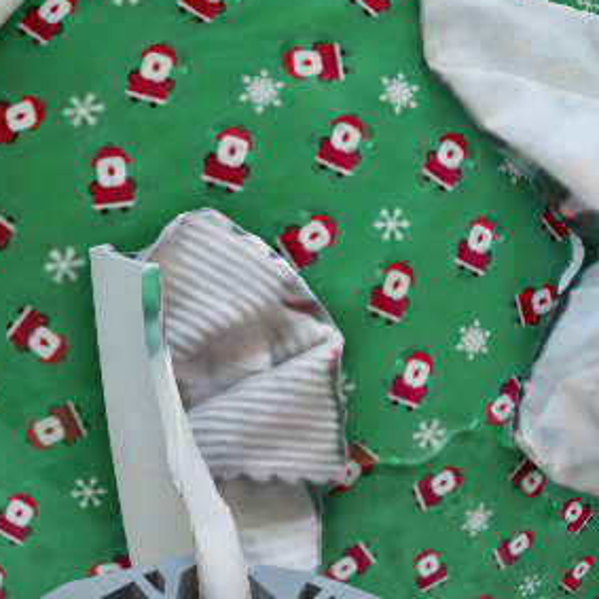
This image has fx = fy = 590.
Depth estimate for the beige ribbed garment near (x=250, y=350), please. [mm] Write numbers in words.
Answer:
One hundred ninety-two millimetres.
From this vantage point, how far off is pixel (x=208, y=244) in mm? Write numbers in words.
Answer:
One hundred eighty-six millimetres.
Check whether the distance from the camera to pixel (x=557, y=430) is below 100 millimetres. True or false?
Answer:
False.
